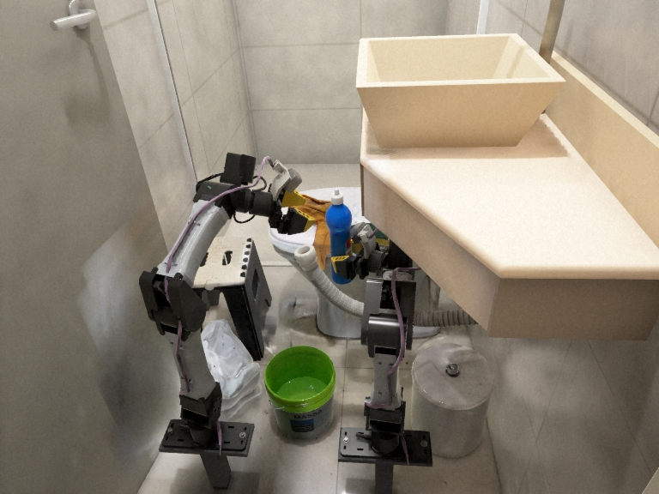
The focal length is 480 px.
Input: Compare the surface at column 377, row 209 with the blue cleaner bottle near column 341, row 235: which one is closer to the camera?
Output: The closer one is the surface at column 377, row 209.
Input: Compare the waste bin lid near column 443, row 373 with the surface at column 485, row 132: which one is closer to the camera?
Output: The closer one is the surface at column 485, row 132.
Input: Compare the white corrugated drain hose near column 337, row 299 with the surface at column 47, row 309: which one is closer to the camera?
Output: The closer one is the surface at column 47, row 309.
Input: Compare the surface at column 18, row 320 with the surface at column 281, row 185: which one is closer to the camera?
Output: The closer one is the surface at column 18, row 320.
Input: Compare the surface at column 405, row 225 with the round waste bin near column 442, row 425: which one is closer to the camera?
Output: The closer one is the surface at column 405, row 225.
Input: I want to know how far the surface at column 66, row 428 is from the camera. Roughly is fine.
Output: 38 inches.
Input: So how far is the white corrugated drain hose near column 337, row 299 from the surface at column 485, row 132? Roughly is fine.
Output: Estimated: 21 inches.
